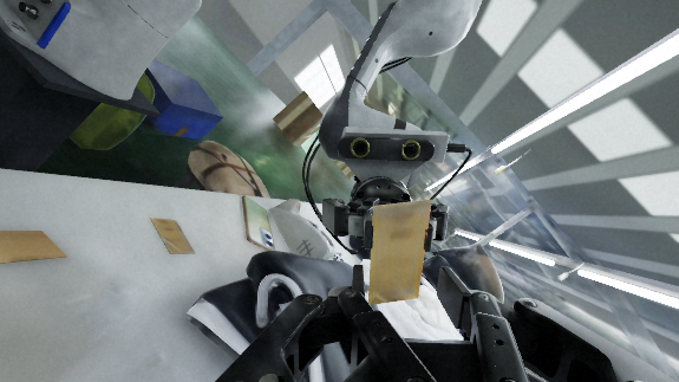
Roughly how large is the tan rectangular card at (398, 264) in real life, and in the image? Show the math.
True size ≈ 7.5 cm
Edges: (397, 301), (402, 202)
Size in pixels = √((402 − 397)² + (301 − 202)²) = 99 px
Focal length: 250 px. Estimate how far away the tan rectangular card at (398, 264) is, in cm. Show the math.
Depth = focal length × true size / size in pixels = 250 × 7.5 / 99 = 18.9 cm
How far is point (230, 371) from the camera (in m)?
0.07
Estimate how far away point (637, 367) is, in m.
0.08
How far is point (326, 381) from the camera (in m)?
0.32
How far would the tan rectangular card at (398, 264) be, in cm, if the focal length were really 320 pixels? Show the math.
Depth = focal length × true size / size in pixels = 320 × 7.5 / 99 = 24.2 cm
